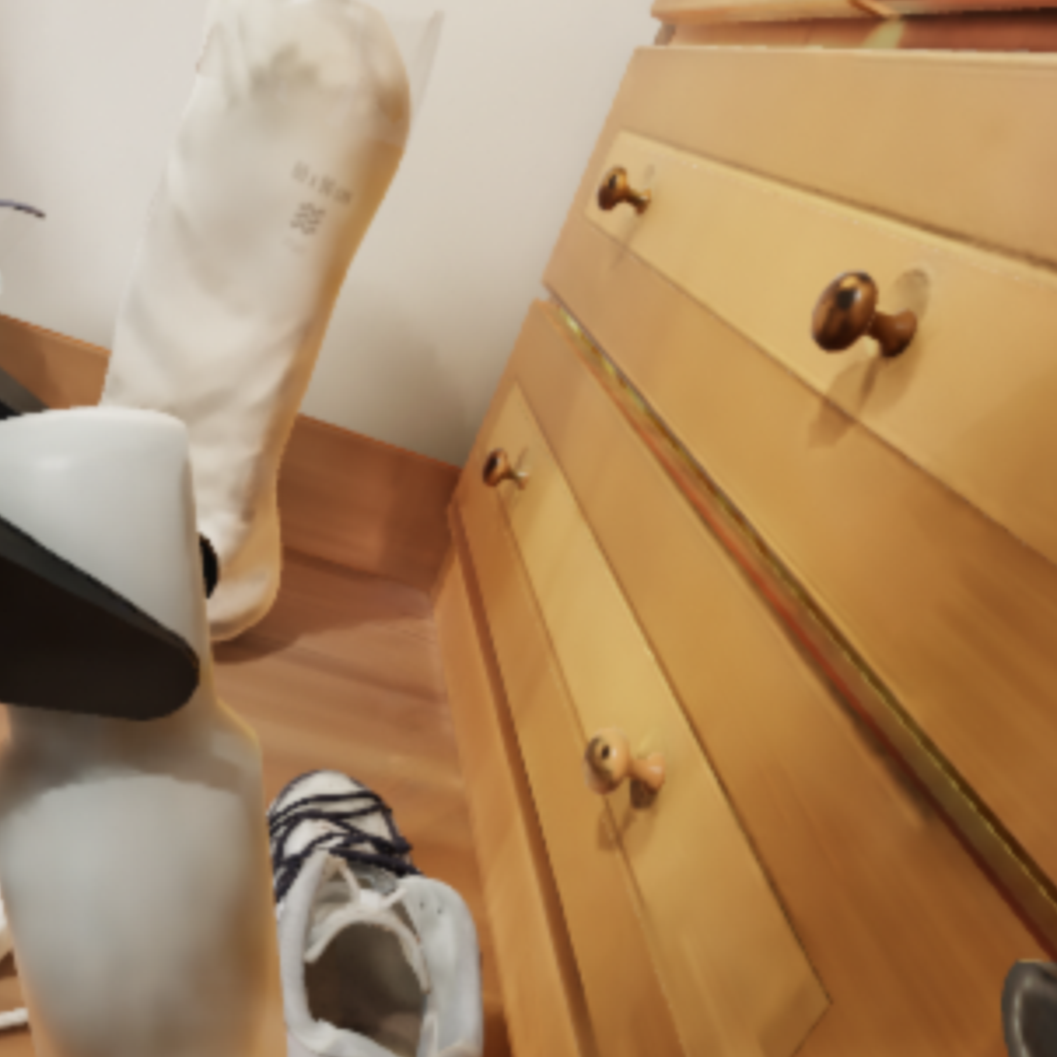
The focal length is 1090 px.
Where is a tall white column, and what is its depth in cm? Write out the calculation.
Location: (327, 131)
Endpoints: (136, 251), (331, 310)
Size in the image = √((331 − 136)² + (310 − 251)²) = 204 px
Actual size ≈ 13.1 cm
Depth = focal length × actual size / size in the image = 1090 × 13.1 / 204 = 70.0 cm
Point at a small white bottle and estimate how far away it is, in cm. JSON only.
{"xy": [155, 932], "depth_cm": 10.3}
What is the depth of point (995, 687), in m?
0.297
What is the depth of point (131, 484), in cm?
9.0
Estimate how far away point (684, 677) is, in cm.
46.9
